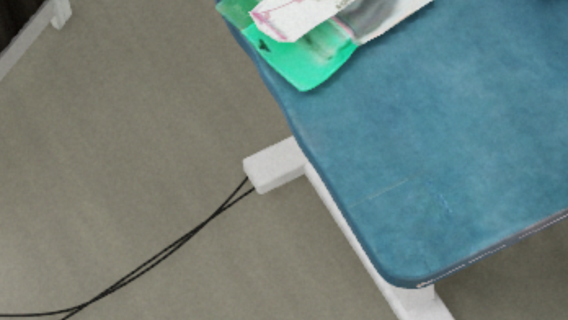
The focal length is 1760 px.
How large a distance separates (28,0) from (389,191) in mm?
1147

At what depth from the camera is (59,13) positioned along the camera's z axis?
9.988ft

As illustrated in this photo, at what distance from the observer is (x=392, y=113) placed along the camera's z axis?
2043 mm

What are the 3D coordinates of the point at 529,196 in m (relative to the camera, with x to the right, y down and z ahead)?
(0.275, 0.041, 1.971)

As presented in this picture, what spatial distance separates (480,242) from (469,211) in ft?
0.136

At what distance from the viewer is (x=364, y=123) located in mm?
2039

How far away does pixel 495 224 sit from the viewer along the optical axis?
1.955 metres

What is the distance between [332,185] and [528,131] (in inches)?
9.24

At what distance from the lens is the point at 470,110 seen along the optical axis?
2039 millimetres

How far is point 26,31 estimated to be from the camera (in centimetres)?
297.4

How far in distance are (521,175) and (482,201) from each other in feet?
0.186

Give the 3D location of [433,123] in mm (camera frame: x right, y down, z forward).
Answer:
(172, -42, 2032)

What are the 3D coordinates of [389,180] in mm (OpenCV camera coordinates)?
(119, 23, 1995)

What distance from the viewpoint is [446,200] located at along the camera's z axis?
1.976 metres

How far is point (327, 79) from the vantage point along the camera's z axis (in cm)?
207.6

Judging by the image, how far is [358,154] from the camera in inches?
79.38
